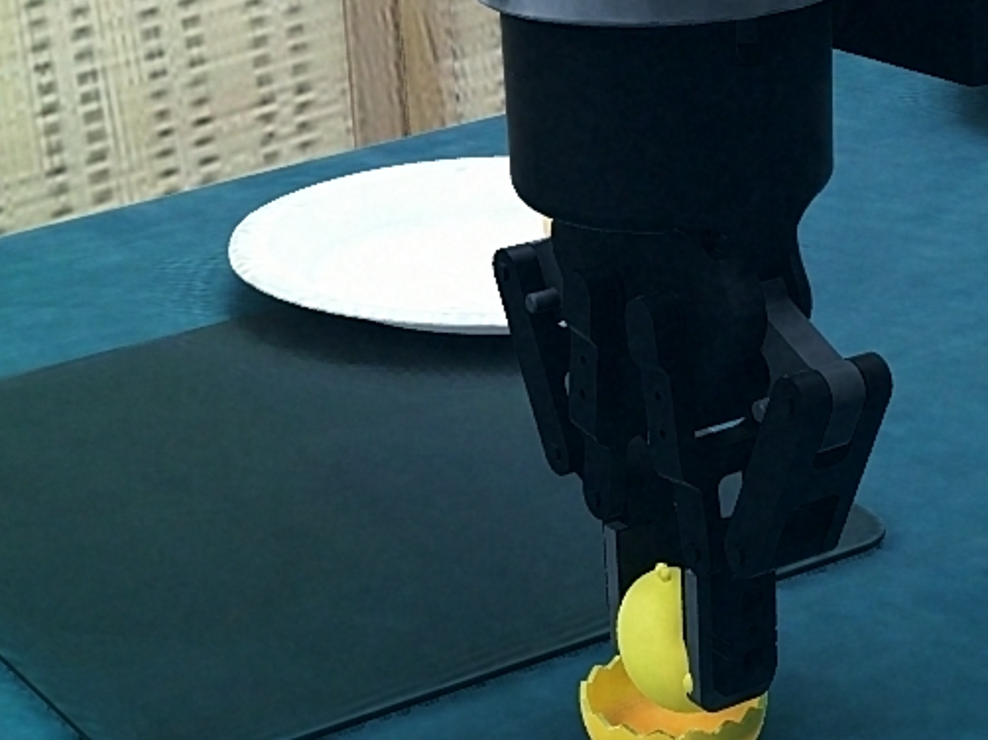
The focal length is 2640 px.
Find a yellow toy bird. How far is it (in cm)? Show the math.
Location: (642, 609)
Edges: (643, 574), (666, 708)
Size in the image = √((666 - 643)² + (708 - 574)²) = 136 px
Actual size ≈ 3.3 cm
Depth = focal length · actual size / size in the image = 2640 · 3.3 / 136 = 64.1 cm
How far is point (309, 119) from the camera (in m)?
1.500
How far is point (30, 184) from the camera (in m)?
1.417
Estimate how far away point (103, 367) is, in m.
0.931
